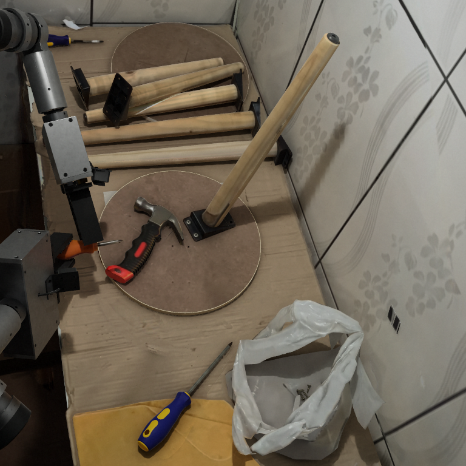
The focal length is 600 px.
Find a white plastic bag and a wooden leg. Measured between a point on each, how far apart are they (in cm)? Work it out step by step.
White plastic bag: pixel (292, 437), depth ~ 78.3 cm
Wooden leg: pixel (121, 96), depth ~ 110.4 cm
Gap across the image ~ 58.3 cm
Depth gap = 110.4 - 78.3 = 32.1 cm
Distance = sqrt(gap across the image**2 + depth gap**2) = sqrt(58.3**2 + 32.1**2) = 66.6 cm
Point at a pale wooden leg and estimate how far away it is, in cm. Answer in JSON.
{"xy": [182, 157], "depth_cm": 112.4}
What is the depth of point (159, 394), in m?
0.917
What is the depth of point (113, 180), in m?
1.104
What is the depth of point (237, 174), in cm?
95.9
